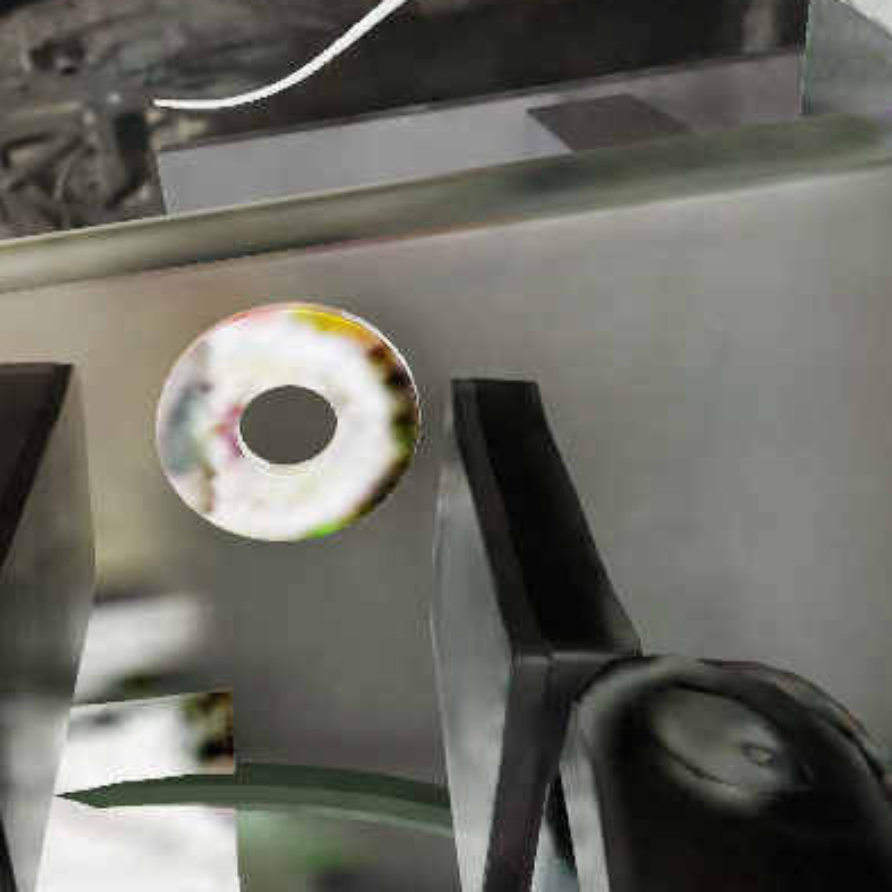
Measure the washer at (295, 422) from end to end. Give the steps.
True size ≈ 2.2 cm
Edges: (156, 422), (421, 422)
Size in pixels = 421 − 156 = 265 px
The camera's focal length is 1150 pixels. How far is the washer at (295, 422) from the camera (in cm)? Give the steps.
Depth = focal length × true size ÷ size in pixels = 1150 × 2.2 ÷ 265 = 9.5 cm
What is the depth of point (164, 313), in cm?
9.4
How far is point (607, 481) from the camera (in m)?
0.101
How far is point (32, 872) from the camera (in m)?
0.068
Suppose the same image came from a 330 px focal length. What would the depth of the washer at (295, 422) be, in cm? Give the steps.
Depth = focal length × true size ÷ size in pixels = 330 × 2.2 ÷ 265 = 2.7 cm
